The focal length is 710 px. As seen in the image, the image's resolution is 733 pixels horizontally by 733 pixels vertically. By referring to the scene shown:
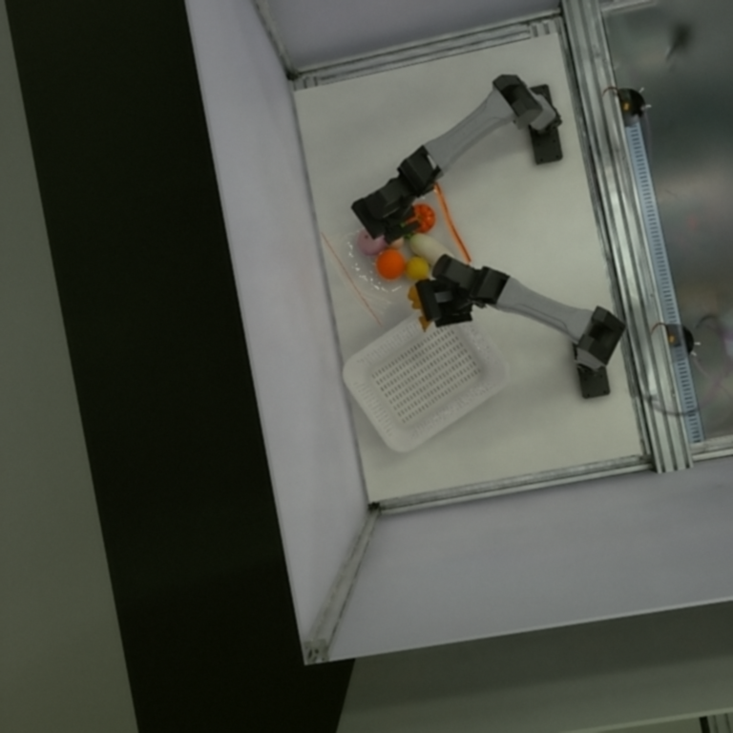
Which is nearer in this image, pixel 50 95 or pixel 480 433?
pixel 480 433

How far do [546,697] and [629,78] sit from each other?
1511 mm

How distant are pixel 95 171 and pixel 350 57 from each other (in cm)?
128.9

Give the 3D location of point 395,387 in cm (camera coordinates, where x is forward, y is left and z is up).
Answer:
(186.8, -7.6, -5.6)

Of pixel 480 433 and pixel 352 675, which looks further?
pixel 480 433

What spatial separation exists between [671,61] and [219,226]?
1.612 meters

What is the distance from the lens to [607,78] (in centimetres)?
183.7

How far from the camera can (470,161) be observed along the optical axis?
73.22 inches

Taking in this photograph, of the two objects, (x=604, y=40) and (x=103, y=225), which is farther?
(x=103, y=225)

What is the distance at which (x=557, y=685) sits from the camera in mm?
1054

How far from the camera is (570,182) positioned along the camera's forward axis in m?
1.837

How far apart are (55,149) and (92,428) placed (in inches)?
42.70

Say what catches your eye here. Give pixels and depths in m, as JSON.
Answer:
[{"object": "orange round fruit", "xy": [390, 269], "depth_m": 1.799}, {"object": "white plastic basket", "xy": [489, 374], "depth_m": 1.822}, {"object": "clear zip top bag", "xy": [343, 251], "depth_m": 1.844}]

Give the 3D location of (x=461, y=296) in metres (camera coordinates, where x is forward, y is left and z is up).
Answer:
(1.551, -0.206, 0.152)

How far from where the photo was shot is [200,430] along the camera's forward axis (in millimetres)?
2690

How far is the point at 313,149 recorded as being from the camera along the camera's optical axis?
1896 millimetres

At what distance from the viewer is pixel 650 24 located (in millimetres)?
1824

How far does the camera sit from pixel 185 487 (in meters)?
2.692
